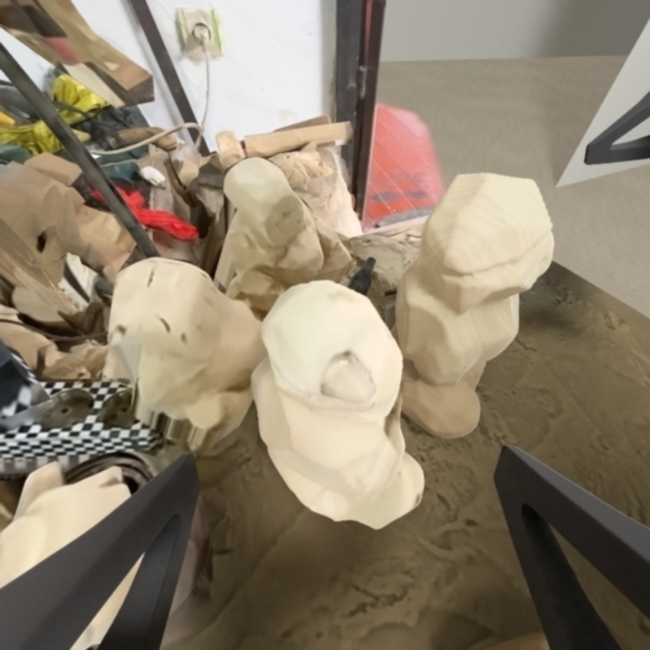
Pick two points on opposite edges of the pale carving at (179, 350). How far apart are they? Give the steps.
Physical span ~ 12.4 cm
Edge pixels: (154, 427), (206, 273)
Span in pixels = sqrt((206 - 154)**2 + (427 - 273)**2) = 163 px
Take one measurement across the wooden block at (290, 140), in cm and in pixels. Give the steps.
Physical span ~ 22.2 cm
Edge pixels: (246, 147), (352, 132)
Span in pixels = sqrt((352 - 246)**2 + (147 - 132)**2) = 107 px
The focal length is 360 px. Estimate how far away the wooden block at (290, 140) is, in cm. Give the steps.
Depth = focal length * physical span / span in pixels = 360 * 22.2 / 107 = 74.7 cm
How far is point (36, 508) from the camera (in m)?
0.175
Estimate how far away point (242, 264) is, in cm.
32.7
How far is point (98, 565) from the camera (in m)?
0.062
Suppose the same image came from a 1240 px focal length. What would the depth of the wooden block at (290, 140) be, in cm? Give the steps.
Depth = focal length * physical span / span in pixels = 1240 * 22.2 / 107 = 257.3 cm
